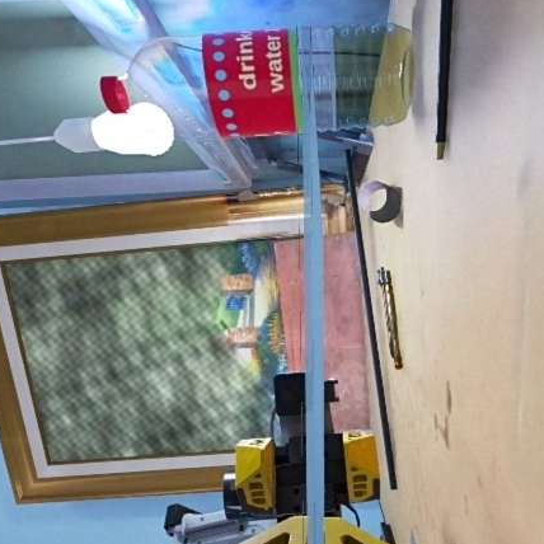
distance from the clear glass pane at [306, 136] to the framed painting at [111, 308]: 1.30 m
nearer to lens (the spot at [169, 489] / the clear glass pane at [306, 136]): The clear glass pane at [306, 136]
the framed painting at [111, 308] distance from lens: 1.28 m
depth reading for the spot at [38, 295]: 1.32 m
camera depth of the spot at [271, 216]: 1.20 m
